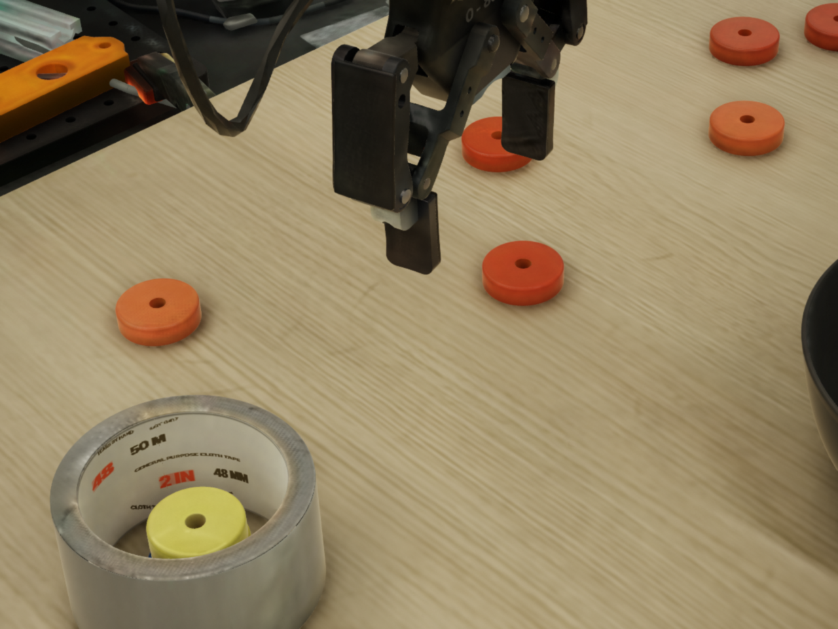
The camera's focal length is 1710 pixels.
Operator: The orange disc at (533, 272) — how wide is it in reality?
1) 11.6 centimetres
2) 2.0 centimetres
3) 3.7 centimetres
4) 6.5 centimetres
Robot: 3) 3.7 centimetres
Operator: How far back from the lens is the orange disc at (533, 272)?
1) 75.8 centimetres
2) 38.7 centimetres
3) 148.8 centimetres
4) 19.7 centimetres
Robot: 1) 75.8 centimetres
